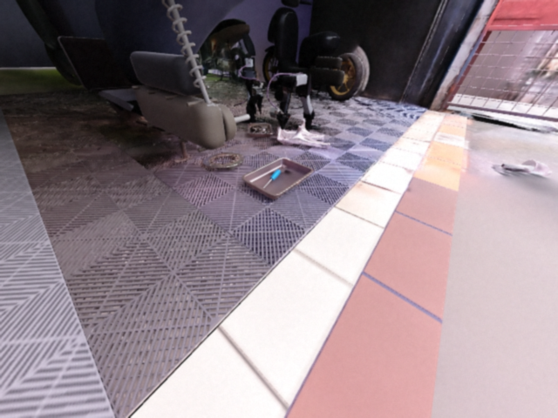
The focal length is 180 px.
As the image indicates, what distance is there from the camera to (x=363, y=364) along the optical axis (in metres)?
0.401

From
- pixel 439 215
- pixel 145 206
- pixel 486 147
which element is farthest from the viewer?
pixel 486 147

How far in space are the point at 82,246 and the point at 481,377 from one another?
1.108 metres

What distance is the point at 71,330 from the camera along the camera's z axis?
0.412 meters

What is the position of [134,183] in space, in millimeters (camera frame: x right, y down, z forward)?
(-668, -119, 847)

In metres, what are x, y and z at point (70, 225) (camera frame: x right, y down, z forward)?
(-0.726, 0.059, 0.637)

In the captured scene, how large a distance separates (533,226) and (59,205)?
76.87 inches

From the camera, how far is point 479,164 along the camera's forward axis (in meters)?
1.253

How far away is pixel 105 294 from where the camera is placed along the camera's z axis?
46.9 centimetres

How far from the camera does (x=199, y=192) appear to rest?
828 millimetres

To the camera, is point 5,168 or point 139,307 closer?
point 139,307

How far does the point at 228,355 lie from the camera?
1.337 feet

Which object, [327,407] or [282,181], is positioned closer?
[327,407]

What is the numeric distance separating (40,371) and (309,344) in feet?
1.777

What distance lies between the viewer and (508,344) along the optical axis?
0.452 m

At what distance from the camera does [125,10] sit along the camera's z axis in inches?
23.55

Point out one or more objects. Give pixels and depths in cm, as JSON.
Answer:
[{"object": "metal brake disc", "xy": [241, 157], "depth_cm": 105.9}, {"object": "metal tray", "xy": [291, 174], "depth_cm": 96.7}]

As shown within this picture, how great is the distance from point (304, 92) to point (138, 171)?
3.663ft
